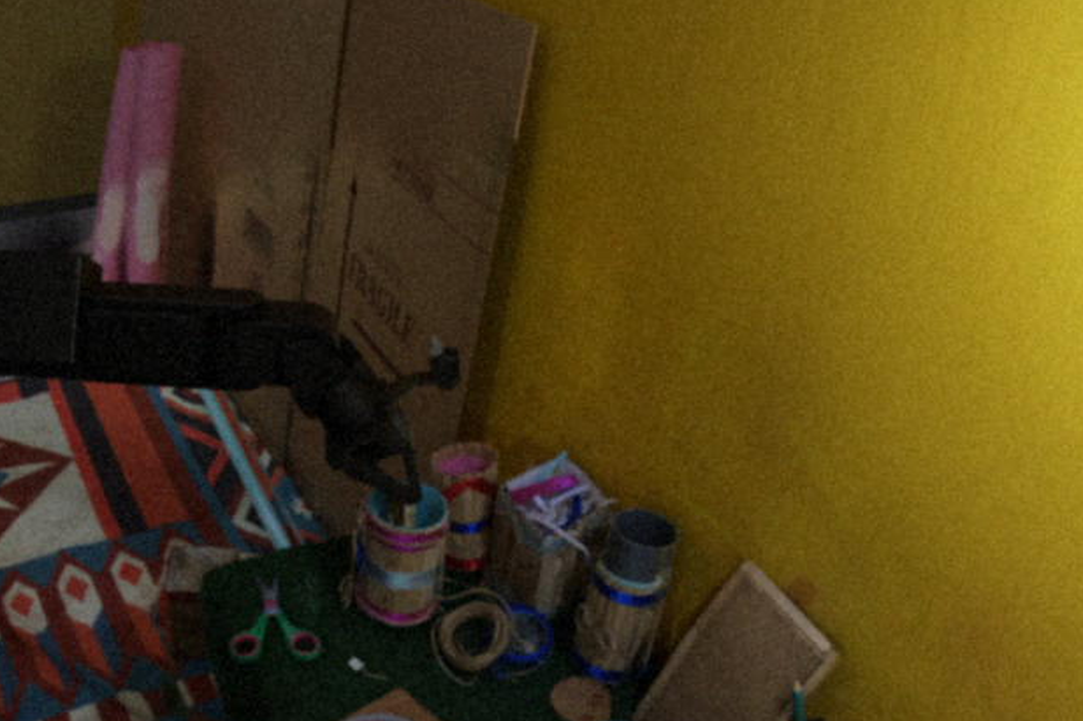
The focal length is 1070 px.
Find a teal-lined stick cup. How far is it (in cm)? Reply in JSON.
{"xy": [399, 586], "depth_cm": 97.9}
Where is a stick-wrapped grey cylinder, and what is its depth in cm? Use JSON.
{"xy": [646, 570], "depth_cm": 92.7}
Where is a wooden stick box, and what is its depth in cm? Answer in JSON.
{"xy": [570, 563], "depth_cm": 101.6}
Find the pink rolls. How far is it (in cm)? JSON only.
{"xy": [143, 150], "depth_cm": 172.9}
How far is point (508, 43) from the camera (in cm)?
98.7
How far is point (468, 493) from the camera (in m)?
1.038
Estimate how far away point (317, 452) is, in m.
1.552
